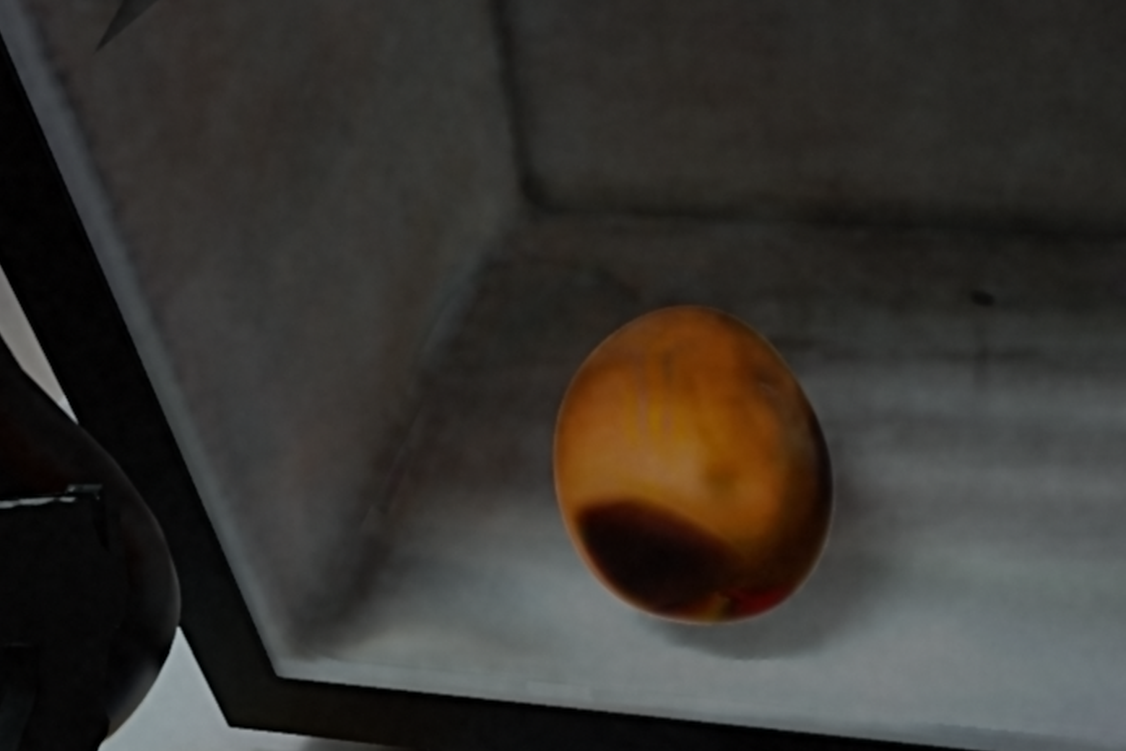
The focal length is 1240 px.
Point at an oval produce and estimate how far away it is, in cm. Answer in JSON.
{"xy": [691, 431], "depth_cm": 29.9}
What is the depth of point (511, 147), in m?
0.465
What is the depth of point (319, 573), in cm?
33.8
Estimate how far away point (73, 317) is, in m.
0.260
